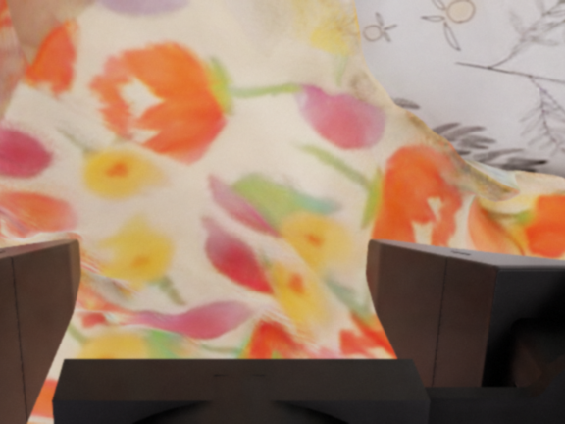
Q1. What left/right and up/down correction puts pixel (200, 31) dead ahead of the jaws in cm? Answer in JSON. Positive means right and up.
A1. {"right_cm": -0.6, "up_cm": 4.9}

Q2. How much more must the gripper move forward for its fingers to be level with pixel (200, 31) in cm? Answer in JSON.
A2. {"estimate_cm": 3.7}

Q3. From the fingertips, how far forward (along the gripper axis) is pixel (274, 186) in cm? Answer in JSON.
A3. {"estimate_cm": 4.4}

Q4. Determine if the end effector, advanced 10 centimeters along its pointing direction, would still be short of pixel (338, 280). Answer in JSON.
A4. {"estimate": false}

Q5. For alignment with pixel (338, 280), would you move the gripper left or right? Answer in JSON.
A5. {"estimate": "right"}

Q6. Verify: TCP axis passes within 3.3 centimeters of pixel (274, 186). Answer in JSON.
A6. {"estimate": true}

